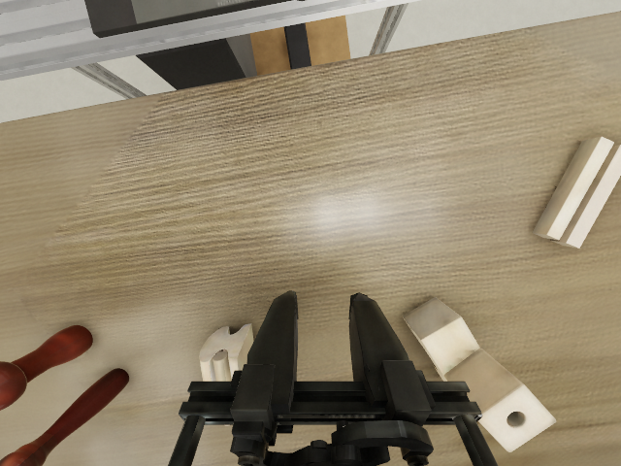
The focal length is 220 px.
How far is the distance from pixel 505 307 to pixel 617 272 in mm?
85

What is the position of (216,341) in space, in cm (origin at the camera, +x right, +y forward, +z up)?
(-6.7, 15.7, -7.7)

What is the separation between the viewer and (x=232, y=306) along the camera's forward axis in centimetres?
17.0

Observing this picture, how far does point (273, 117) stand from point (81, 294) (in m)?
0.199

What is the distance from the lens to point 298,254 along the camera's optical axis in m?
0.164

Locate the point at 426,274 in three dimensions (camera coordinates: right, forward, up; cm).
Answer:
(8.7, 16.5, -3.1)

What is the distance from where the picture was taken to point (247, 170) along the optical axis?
156 millimetres

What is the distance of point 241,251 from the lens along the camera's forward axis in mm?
164

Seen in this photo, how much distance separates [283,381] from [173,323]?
14.3 cm

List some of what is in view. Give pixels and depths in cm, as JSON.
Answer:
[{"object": "dark red bowling pin", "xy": [101, 392], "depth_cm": 15.7}, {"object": "wooden bar", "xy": [563, 192], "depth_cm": 15.0}, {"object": "square wooden stick", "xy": [594, 203], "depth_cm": 14.7}, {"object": "wooden cube", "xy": [510, 399], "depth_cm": 11.2}, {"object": "wooden block", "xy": [445, 346], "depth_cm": 14.0}]

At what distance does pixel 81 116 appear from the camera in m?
0.153

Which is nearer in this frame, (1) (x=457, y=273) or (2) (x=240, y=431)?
(2) (x=240, y=431)

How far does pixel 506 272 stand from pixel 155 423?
1.010 ft

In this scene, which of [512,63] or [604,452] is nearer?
[512,63]

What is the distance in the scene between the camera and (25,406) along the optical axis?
18.4 centimetres

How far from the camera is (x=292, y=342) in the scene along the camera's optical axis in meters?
0.084

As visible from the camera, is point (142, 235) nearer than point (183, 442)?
No

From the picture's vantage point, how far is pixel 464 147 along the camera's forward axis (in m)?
0.153
